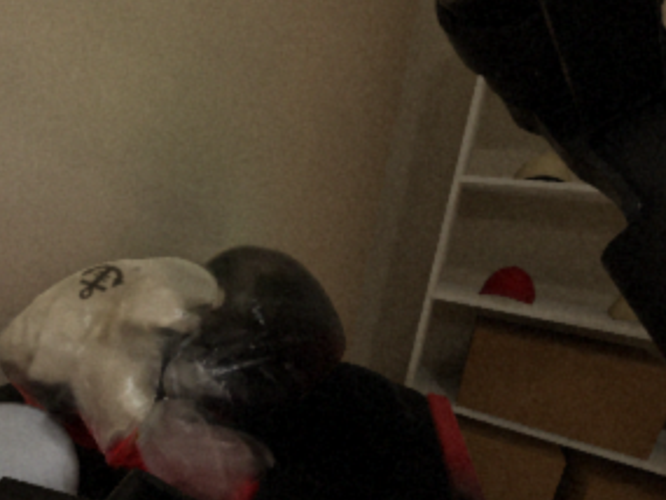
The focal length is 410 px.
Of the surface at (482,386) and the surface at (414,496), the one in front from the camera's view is the surface at (414,496).
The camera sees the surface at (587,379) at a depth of 52.0 inches.
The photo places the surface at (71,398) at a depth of 8.7 inches.
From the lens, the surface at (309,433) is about 13.9 inches away.
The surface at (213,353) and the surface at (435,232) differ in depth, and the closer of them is the surface at (213,353).
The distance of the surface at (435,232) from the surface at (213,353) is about 61.8 inches.
